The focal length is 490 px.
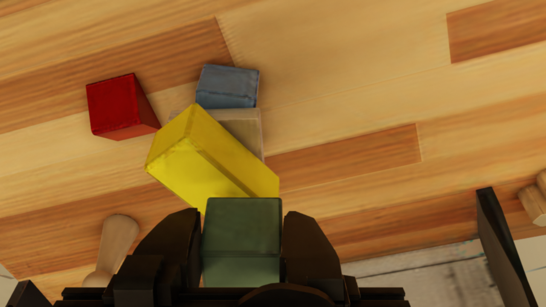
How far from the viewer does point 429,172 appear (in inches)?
11.75

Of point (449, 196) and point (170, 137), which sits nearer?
point (170, 137)

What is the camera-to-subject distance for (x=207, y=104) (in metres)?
0.239

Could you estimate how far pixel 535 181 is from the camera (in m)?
0.301

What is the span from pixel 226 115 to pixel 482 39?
13.3 cm

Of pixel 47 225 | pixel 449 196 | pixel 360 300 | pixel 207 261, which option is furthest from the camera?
pixel 47 225

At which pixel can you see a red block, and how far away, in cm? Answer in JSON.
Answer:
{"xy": [132, 116], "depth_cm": 25.7}

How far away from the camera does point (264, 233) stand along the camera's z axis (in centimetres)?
17.8

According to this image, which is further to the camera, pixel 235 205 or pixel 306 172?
pixel 306 172

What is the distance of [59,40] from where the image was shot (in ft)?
0.825

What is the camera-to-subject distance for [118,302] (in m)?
0.131

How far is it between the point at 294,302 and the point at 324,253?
2.8 cm

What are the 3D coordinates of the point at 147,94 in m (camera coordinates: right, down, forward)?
(-0.069, -0.033, 0.269)

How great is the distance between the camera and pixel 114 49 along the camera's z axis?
254 mm

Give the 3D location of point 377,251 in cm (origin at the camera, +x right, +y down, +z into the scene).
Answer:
(7.3, 6.8, 34.3)

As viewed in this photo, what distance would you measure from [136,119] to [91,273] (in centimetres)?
10.2

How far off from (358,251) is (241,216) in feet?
0.592

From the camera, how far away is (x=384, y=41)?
0.811 feet
